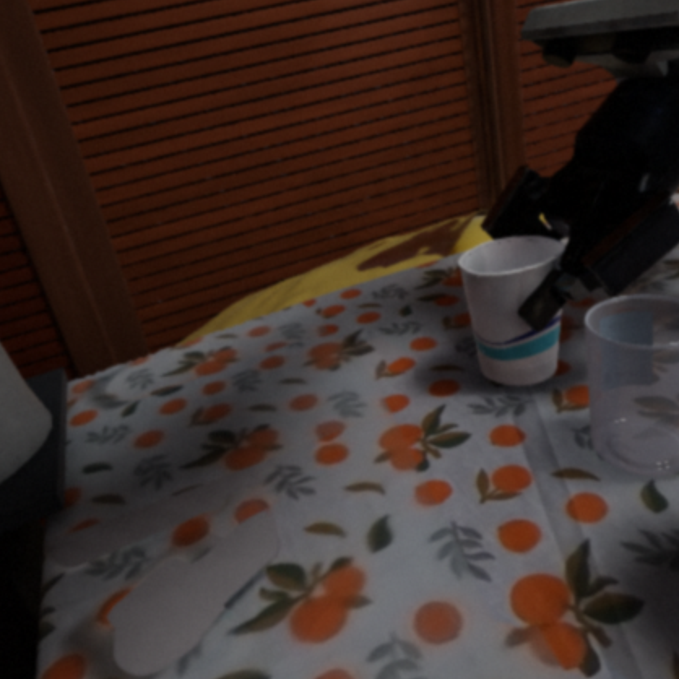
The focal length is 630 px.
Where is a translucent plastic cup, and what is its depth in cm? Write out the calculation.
Pixel: (653, 421)
Edges: (648, 294), (648, 475)
Apparent size = 475 - 294 = 181 px
Actual size ≈ 9.6 cm
Depth = focal length * actual size / apparent size = 630 * 9.6 / 181 = 33.4 cm
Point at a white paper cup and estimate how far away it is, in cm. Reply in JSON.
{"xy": [509, 280], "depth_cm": 39.1}
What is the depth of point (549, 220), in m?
0.430
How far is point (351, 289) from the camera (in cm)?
63.5
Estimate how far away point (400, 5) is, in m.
1.011
